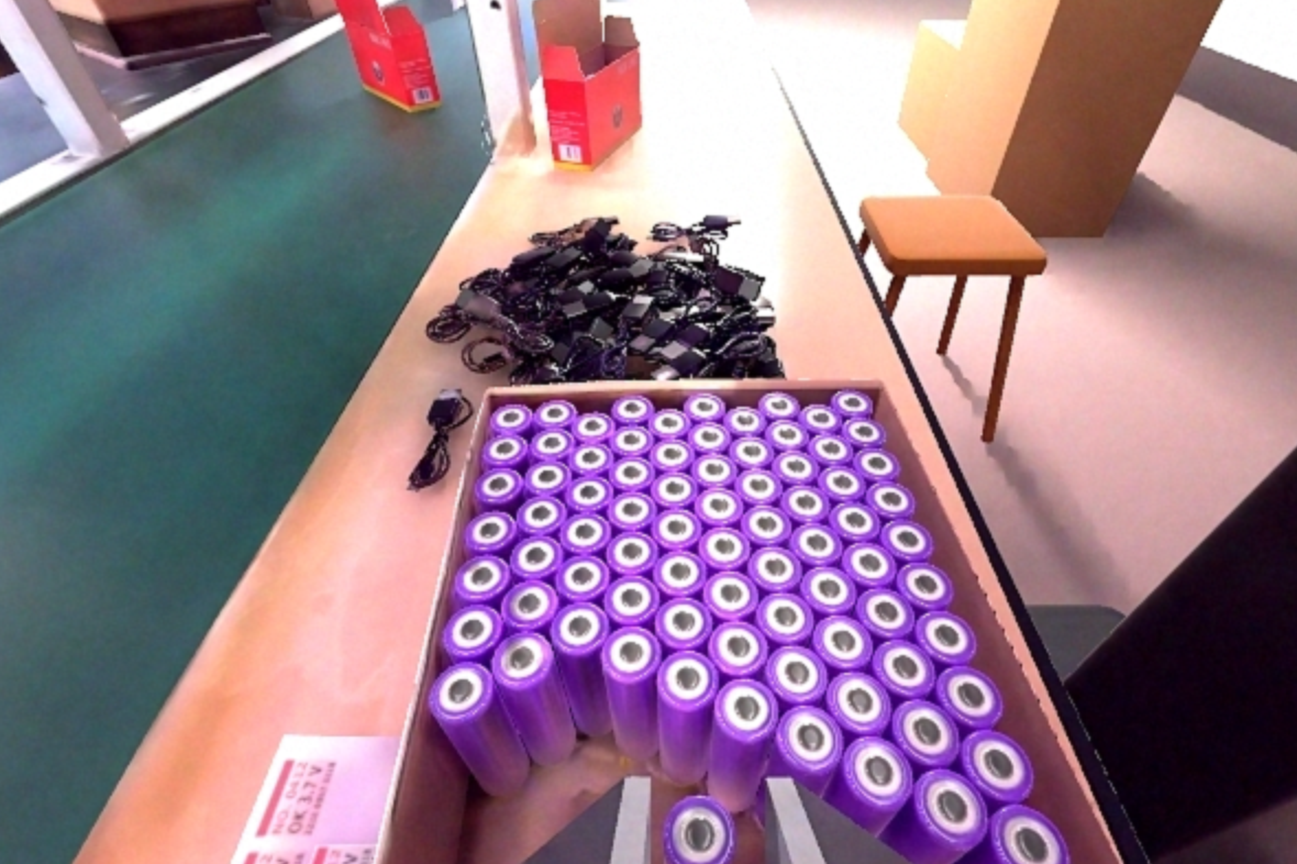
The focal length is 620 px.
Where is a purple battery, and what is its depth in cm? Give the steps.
Position in the image: (686, 843)
Endpoints: (663, 860), (732, 860)
Apparent size = 732 - 663 = 69 px
Physical size ~ 1.6 cm
Depth = focal length * physical size / apparent size = 620 * 1.6 / 69 = 14.4 cm
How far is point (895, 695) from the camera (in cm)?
17.7
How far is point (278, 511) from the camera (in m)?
0.32
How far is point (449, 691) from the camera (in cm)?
17.6
